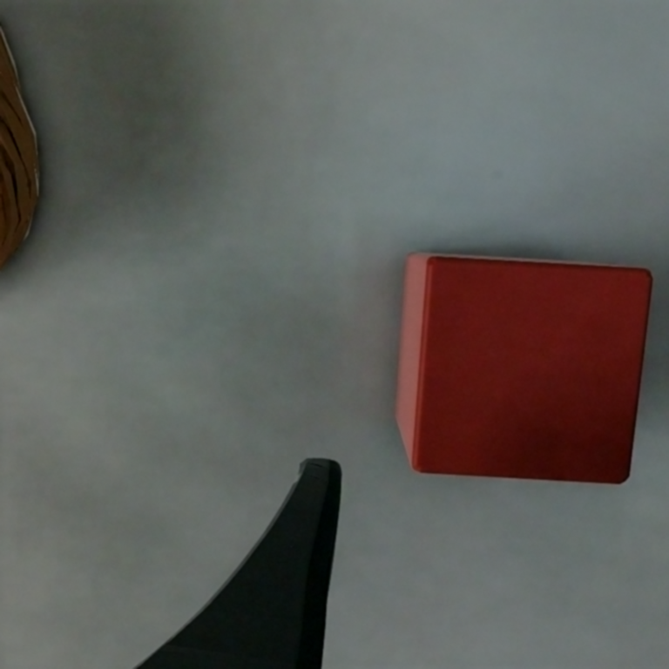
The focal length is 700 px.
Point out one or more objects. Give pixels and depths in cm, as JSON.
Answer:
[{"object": "red cube", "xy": [549, 340], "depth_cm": 15.2}]

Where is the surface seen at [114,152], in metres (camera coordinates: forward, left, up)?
(0.196, 0.062, 0.051)

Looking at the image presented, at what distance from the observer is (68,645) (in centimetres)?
21.7

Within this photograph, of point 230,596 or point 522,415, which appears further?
point 522,415

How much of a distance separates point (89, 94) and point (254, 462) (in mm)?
115

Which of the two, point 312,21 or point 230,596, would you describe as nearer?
point 230,596

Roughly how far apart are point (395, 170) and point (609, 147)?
6.0cm

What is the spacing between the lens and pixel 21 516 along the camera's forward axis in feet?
0.69

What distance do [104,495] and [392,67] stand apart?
0.15 meters

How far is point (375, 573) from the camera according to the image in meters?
0.21

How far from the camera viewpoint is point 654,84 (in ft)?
0.63

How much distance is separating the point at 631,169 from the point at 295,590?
0.16 m

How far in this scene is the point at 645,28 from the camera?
190 mm

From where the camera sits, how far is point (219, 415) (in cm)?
20.6

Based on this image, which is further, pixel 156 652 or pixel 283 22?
pixel 283 22

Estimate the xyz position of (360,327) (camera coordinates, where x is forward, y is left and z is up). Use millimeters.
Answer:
(202, -7, 2)

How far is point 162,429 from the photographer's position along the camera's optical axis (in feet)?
0.68

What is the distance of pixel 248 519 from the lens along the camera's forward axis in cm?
21.1
